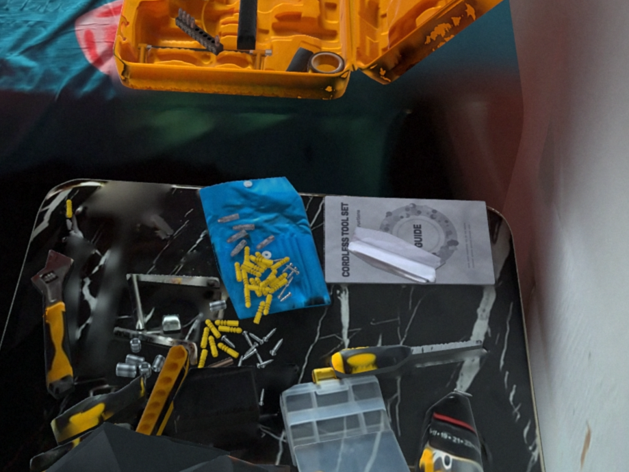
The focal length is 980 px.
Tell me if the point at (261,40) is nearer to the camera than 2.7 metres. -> yes
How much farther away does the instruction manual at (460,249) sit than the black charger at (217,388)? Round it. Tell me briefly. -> Roughly 0.16 metres.
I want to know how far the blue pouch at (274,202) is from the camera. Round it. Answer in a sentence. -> The depth is 1.08 metres.
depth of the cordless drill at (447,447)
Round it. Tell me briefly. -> Maybe 0.86 metres.
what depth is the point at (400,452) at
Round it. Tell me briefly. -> Around 0.88 metres.
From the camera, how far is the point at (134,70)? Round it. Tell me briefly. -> 1.17 metres, roughly.
